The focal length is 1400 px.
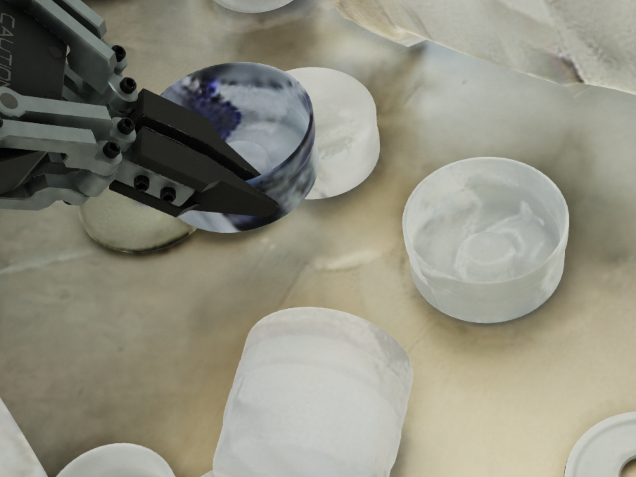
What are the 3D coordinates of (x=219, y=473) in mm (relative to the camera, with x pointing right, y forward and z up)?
(-32, 453, -76)

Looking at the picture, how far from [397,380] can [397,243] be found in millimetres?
102

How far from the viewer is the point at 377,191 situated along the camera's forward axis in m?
0.57

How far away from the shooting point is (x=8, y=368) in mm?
537

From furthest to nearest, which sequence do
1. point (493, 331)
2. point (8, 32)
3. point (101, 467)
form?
point (493, 331), point (101, 467), point (8, 32)

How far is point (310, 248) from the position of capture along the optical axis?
21.90 inches

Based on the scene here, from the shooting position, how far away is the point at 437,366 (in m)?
0.51

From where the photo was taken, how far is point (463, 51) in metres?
0.57

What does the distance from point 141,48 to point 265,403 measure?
25.3 cm

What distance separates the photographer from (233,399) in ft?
1.49

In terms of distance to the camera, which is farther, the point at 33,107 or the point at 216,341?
the point at 216,341

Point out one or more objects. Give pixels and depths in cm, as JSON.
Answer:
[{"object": "white cap", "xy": [475, 269], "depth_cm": 52.9}]

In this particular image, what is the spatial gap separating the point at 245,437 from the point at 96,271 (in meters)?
0.15

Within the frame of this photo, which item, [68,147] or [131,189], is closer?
[68,147]

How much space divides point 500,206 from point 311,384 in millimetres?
147

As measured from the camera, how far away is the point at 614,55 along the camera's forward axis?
0.53m

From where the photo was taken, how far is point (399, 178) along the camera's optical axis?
0.57m

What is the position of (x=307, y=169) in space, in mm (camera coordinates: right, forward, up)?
(-4, 494, 24)
